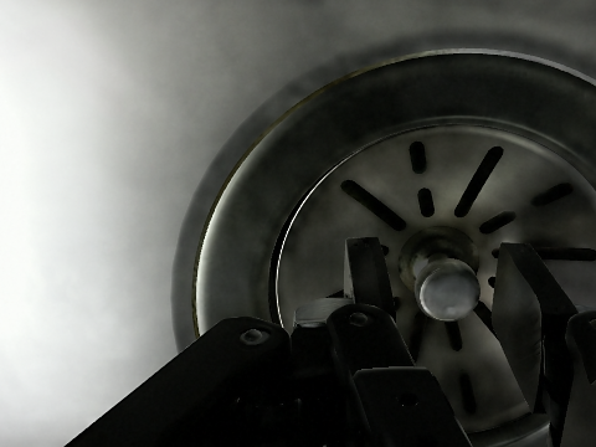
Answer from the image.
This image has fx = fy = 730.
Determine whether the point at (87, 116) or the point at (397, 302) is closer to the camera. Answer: point at (87, 116)
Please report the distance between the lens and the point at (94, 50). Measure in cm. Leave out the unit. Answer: 14.5
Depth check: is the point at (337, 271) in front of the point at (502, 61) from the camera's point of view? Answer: Nope
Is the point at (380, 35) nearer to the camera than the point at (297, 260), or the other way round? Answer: point at (380, 35)
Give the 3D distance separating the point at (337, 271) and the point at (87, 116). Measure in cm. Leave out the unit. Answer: 7.2
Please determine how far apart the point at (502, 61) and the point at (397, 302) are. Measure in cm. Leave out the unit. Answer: 7.1
